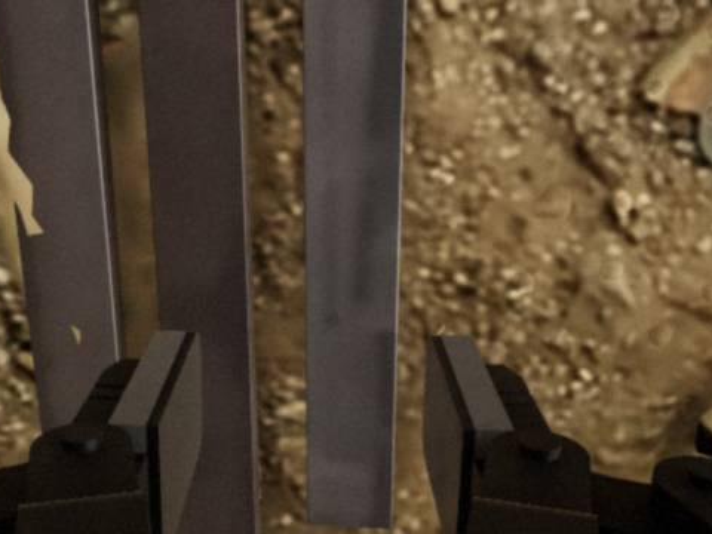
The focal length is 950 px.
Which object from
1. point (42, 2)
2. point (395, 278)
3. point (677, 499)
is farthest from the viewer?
point (395, 278)

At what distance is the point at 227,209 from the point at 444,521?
12.5cm

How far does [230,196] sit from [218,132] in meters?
0.017

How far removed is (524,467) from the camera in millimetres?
111

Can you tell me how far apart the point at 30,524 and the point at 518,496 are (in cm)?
5.2

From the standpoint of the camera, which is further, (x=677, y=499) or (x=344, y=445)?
(x=344, y=445)

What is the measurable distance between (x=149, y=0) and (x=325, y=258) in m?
0.077

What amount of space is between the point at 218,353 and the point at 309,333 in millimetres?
25

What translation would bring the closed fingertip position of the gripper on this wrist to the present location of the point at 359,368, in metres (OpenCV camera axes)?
(0.008, 0.006, 0.102)

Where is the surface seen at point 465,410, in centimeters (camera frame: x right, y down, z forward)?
(1.5, 1.9, 12.8)

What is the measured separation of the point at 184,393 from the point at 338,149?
0.356 feet

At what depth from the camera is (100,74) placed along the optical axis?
23.6 centimetres

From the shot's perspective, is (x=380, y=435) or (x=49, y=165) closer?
(x=49, y=165)

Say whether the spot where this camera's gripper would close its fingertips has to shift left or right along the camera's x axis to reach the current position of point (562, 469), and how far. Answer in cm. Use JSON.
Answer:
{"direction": "right", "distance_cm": 3.1}

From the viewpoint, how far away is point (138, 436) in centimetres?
12.1

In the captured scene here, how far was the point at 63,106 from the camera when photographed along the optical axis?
0.235 m

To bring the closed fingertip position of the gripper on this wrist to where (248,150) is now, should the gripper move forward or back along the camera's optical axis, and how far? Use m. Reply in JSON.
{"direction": "forward", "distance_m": 0.090}

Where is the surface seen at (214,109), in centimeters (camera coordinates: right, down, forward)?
(-3.5, -3.9, 23.3)

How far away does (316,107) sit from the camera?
0.233 meters

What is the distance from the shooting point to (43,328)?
256mm

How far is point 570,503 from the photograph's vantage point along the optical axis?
0.104 m

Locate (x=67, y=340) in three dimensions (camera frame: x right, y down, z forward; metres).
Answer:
(-0.079, 0.020, 0.257)

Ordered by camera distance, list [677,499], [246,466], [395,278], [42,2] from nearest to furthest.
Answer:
[677,499] < [42,2] < [395,278] < [246,466]

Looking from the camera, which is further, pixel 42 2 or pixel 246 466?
pixel 246 466

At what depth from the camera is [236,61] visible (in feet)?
0.752

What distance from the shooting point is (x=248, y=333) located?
0.831ft

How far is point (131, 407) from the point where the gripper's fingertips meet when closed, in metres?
0.037
